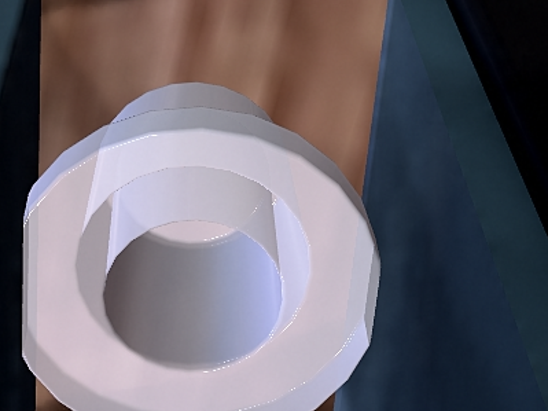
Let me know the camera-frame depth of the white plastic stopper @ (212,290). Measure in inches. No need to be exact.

3

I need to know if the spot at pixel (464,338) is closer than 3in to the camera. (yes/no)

Yes

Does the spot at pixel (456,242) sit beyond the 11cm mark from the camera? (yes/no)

No

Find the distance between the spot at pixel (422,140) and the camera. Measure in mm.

55

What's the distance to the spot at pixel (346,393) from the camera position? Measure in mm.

72

